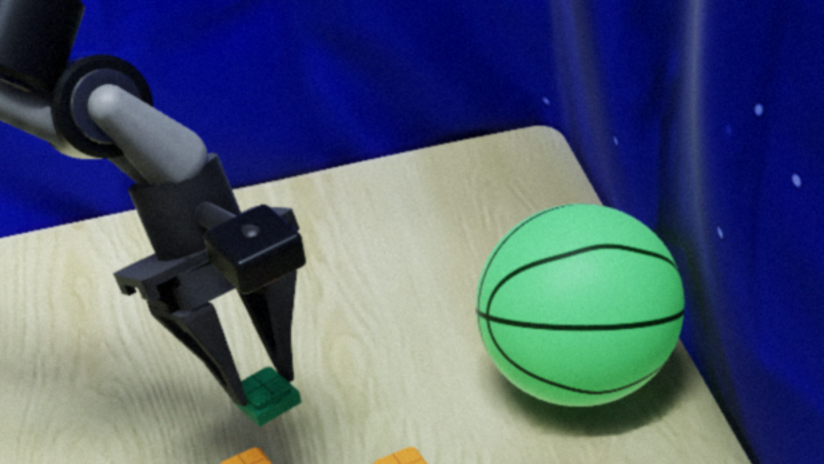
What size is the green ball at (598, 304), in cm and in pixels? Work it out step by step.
Actual span ≈ 13.4 cm
Opposite edges: (475, 304), (683, 304)
Span in the image = 683 - 475 = 208 px
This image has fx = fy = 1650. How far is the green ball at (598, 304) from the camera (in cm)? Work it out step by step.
Depth = focal length · actual span / span in the image = 1650 · 13.4 / 208 = 106.3 cm
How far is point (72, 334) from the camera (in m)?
1.241
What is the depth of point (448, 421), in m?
1.126
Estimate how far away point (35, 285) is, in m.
1.293
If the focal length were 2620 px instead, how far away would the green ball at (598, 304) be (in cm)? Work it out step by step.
Depth = focal length · actual span / span in the image = 2620 · 13.4 / 208 = 168.8 cm
